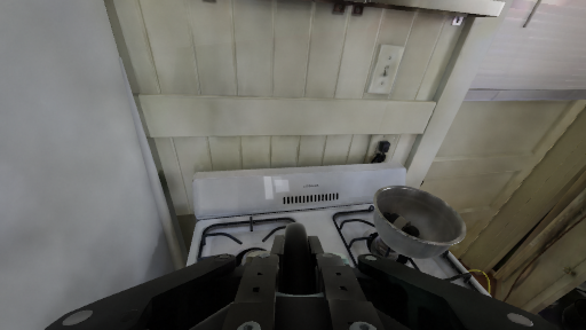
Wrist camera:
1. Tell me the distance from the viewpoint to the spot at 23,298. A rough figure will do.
about 20 cm
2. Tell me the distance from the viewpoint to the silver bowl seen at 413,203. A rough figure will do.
about 53 cm
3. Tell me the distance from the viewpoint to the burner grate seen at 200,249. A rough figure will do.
about 47 cm
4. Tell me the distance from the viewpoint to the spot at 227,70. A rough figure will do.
about 48 cm
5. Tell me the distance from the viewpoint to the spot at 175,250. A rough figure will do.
about 63 cm
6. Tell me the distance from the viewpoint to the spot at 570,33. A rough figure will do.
about 71 cm
